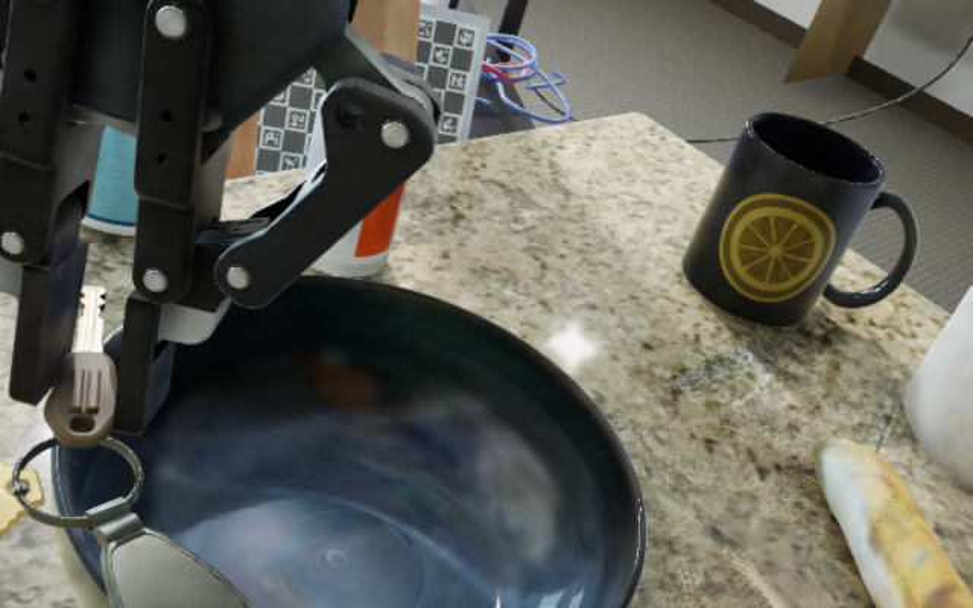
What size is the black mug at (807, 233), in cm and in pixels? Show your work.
Actual size ≈ 12.3 cm
Edge pixels: (714, 190), (904, 279)
Size in the image = √((904 - 714)² + (279 - 190)²) = 210 px
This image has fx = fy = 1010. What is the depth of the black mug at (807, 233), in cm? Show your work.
Distance = focal length · actual size / size in the image = 1010 · 12.3 / 210 = 59.2 cm
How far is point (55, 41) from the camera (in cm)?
19.3
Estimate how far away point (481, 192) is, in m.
0.629
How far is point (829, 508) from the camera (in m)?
0.473
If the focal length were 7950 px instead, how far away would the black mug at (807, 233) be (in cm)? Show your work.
Distance = focal length · actual size / size in the image = 7950 · 12.3 / 210 = 465.6 cm
